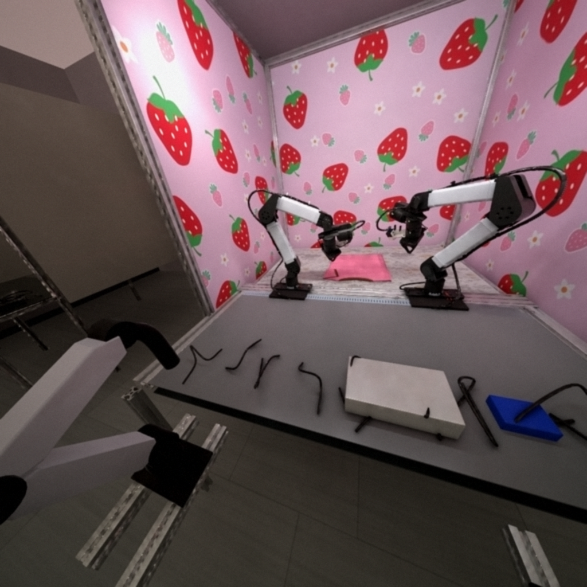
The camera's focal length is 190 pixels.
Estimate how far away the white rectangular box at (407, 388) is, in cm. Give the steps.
Real size ~ 13.3 cm
Endpoints: (398, 424), (413, 366)
Size in the image = sqrt((413 - 398)**2 + (424 - 366)**2) = 60 px
Depth = focal length * real size / size in the image = 190 * 13.3 / 60 = 42.1 cm
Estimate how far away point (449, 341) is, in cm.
57.4
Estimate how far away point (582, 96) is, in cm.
56.2
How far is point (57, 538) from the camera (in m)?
0.826
